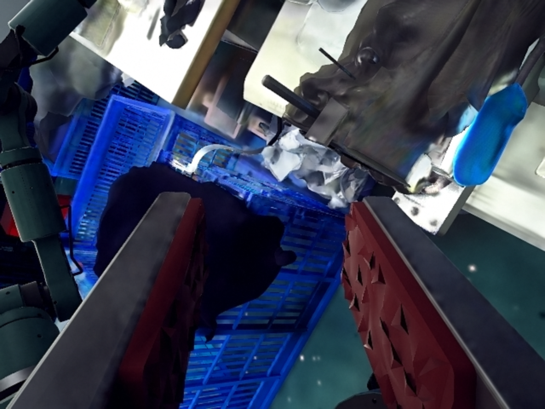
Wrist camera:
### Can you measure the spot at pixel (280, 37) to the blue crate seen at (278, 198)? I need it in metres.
approximately 0.50 meters

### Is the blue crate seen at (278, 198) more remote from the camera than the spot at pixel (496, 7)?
yes

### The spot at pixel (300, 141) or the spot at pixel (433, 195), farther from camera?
the spot at pixel (300, 141)

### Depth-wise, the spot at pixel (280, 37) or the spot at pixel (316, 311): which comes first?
the spot at pixel (280, 37)

